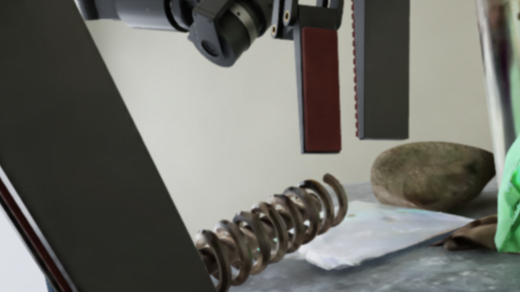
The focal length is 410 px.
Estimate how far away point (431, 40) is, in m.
1.83
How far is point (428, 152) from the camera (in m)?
0.55
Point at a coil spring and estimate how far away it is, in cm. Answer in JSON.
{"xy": [223, 254], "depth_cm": 9.7}
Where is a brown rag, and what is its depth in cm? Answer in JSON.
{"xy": [461, 239], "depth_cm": 41.1}
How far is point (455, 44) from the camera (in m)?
1.78
